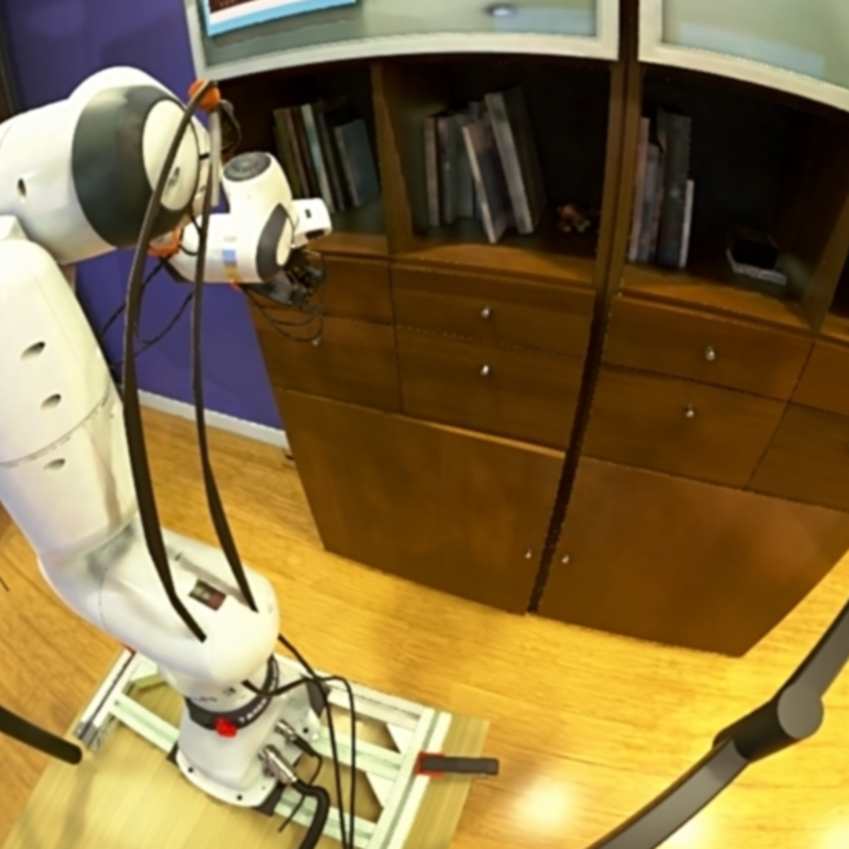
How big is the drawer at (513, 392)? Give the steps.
Physical span ≈ 34.6 cm
Endpoints: (399, 370), (576, 405)
Span in pixels = √((576 - 399)² + (405 - 370)²) = 180 px
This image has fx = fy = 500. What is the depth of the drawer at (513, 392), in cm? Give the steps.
Depth = focal length · physical span / span in pixels = 500 · 34.6 / 180 = 96.1 cm
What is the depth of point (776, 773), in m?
0.87
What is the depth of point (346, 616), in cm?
145.9
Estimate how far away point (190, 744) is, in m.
0.47
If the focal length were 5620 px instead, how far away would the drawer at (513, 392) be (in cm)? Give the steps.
Depth = focal length · physical span / span in pixels = 5620 · 34.6 / 180 = 1080.3 cm
